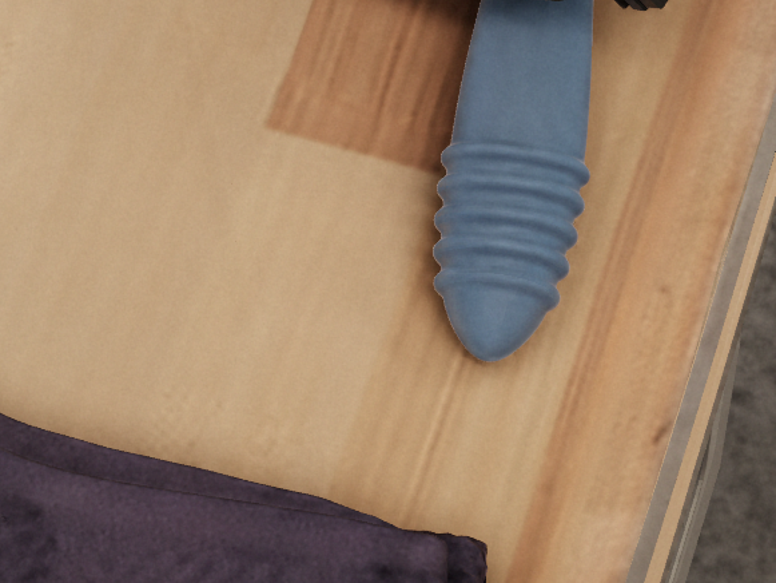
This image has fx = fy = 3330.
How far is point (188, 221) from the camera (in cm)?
55.2
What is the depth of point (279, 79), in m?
0.56
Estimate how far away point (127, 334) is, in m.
0.54
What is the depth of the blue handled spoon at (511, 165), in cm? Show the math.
Actual span ≈ 2.4 cm
Edge pixels: (440, 156), (590, 176)
Span in pixels = √((590 − 440)² + (176 − 156)²) = 151 px
Depth = focal length × actual span ÷ span in pixels = 3330 × 2.4 ÷ 151 = 52.9 cm
